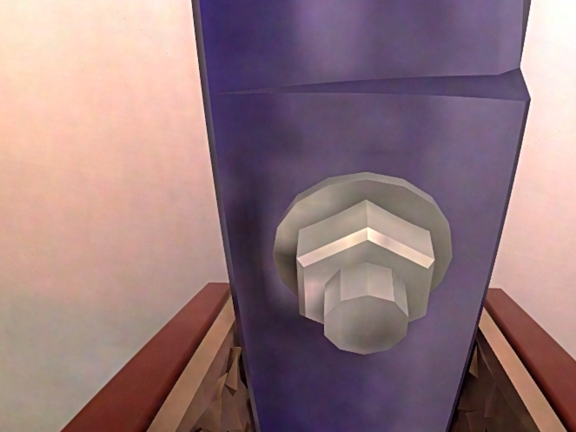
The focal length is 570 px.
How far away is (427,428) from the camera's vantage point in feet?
0.195

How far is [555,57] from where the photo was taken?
9.6 cm

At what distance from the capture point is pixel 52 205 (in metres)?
0.130

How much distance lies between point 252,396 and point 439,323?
2.2 cm

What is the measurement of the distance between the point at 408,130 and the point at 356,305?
1.2cm

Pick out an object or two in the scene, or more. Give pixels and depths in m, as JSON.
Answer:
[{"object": "purple scissors", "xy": [360, 36], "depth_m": 0.035}]

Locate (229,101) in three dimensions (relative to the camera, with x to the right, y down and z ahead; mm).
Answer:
(-4, -8, 38)

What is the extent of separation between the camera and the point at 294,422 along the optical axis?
60 mm

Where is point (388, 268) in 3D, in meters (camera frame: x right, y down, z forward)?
(0.007, 0.004, 0.039)

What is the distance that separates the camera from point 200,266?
0.443 ft

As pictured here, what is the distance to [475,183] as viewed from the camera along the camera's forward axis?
0.040 metres

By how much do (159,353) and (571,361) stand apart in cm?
3.5

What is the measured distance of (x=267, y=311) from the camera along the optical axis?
50mm

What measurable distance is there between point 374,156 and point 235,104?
1.0 centimetres

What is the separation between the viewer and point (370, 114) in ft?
0.123
